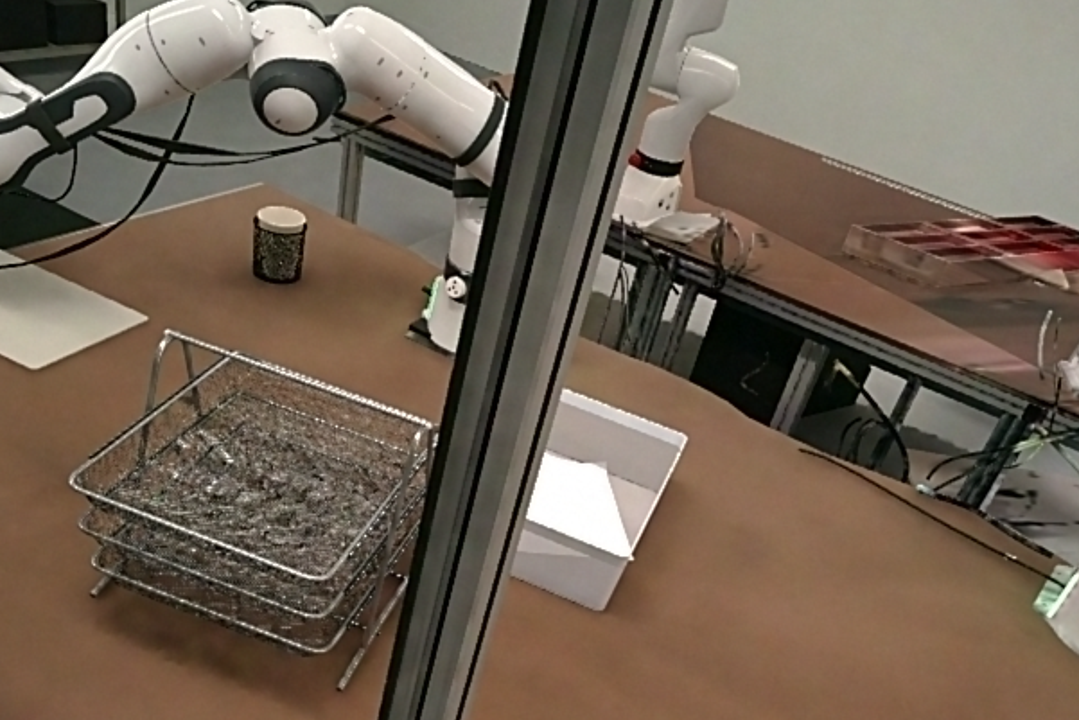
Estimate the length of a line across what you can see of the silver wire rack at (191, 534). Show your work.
True size ~ 31.0 cm
Opposite edges: (100, 448), (398, 561)
Apparent size = sqrt((398 - 100)**2 + (561 - 448)**2) = 319 px
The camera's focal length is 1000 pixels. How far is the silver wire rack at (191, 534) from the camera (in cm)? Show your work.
Distance = focal length * true size / apparent size = 1000 * 31.0 / 319 = 97.2 cm
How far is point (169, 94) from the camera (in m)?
1.315
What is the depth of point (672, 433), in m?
1.428
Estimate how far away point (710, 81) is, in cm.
225.6
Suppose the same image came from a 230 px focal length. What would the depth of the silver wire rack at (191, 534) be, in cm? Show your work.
Distance = focal length * true size / apparent size = 230 * 31.0 / 319 = 22.4 cm
